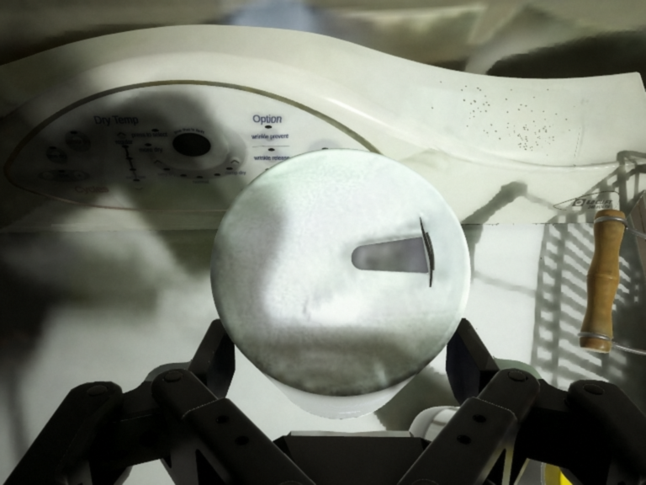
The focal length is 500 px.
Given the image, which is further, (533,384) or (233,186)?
(233,186)

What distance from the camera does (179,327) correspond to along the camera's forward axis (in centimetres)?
48.6

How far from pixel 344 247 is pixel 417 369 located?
4.5 centimetres

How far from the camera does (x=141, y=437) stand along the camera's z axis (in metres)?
0.133

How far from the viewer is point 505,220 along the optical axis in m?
0.515

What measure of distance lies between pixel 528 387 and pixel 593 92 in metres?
0.457

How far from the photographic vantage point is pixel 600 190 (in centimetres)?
48.4

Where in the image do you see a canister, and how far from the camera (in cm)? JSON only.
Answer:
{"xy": [307, 260], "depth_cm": 16.2}

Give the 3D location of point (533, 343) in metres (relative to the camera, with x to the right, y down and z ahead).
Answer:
(0.203, 0.098, 0.480)

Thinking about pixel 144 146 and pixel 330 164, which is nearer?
pixel 330 164

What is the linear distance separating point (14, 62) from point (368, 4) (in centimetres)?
44.8

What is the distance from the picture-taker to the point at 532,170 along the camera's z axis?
18.35 inches

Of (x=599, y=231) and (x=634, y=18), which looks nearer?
(x=599, y=231)

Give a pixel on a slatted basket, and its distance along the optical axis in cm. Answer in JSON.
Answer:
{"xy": [606, 236], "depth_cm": 37.0}

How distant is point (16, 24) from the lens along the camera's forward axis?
0.685 meters

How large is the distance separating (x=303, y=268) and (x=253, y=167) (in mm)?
316

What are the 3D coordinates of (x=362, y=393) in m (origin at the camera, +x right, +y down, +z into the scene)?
(0.012, 0.045, 0.147)

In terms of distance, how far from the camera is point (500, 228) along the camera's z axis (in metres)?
0.518

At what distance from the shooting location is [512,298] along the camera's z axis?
1.625ft
